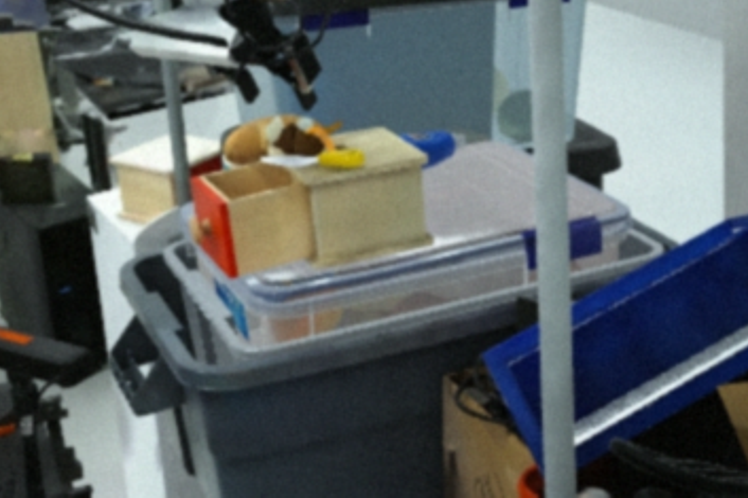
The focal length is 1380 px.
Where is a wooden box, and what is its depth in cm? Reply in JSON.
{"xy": [380, 215], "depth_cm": 157.4}
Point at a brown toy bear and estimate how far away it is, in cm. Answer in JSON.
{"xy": [308, 147], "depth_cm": 157.4}
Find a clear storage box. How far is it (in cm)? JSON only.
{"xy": [488, 272], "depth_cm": 160.9}
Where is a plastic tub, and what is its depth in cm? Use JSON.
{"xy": [212, 348], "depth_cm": 177.4}
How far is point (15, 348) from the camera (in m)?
1.350
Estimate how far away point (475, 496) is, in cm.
155.6
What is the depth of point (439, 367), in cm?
160.7
